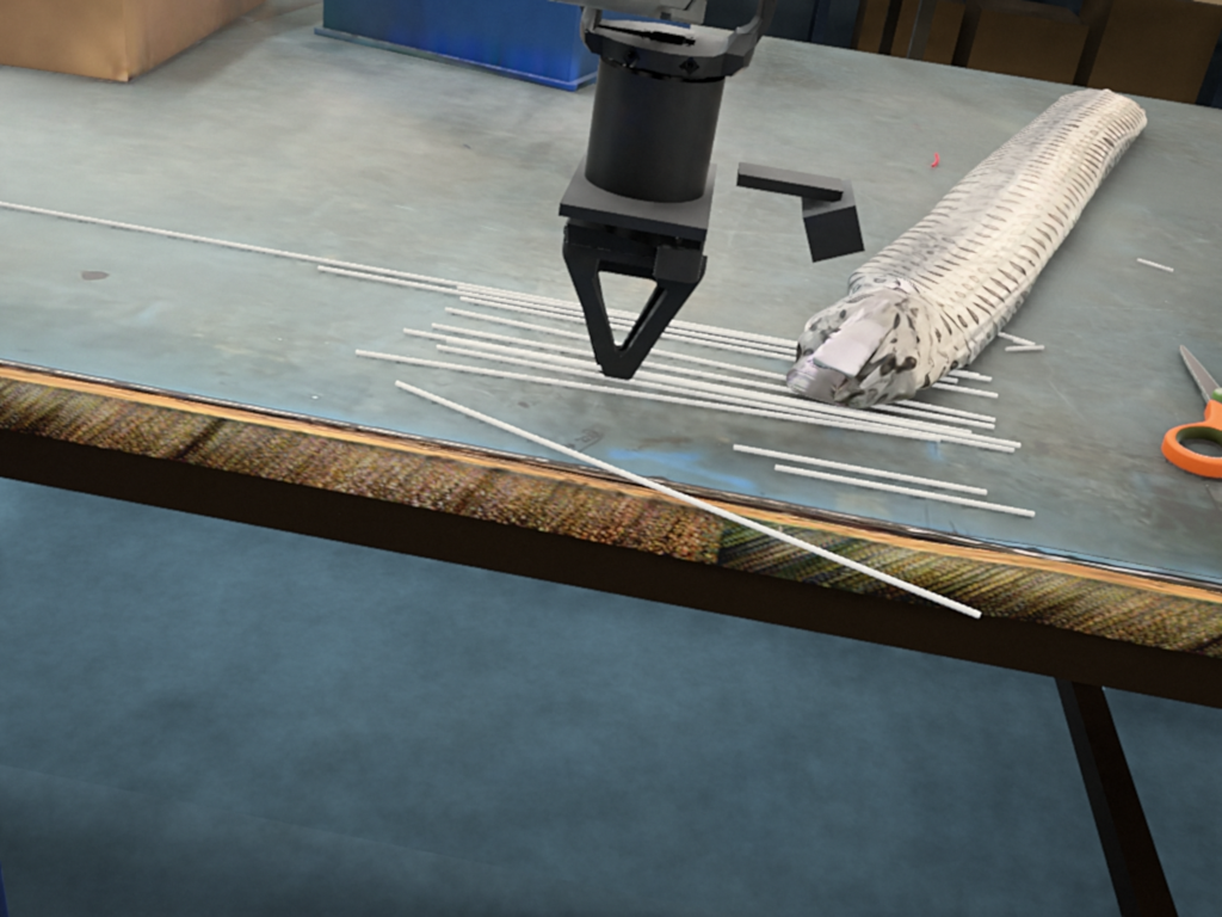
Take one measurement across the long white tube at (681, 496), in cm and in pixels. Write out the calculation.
Real size ≈ 29.7 cm
Opposite edges: (396, 382), (979, 615)
Size in pixels = sqrt((979 - 396)^2 + (615 - 382)^2) = 628 px
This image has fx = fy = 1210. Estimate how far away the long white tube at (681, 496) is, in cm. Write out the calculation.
Distance = focal length * real size / size in pixels = 1210 * 29.7 / 628 = 57.2 cm
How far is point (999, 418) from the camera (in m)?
0.670
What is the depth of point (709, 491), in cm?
56.0
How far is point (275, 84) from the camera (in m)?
1.086
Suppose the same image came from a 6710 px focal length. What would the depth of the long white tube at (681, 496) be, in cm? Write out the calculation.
Distance = focal length * real size / size in pixels = 6710 * 29.7 / 628 = 317.3 cm
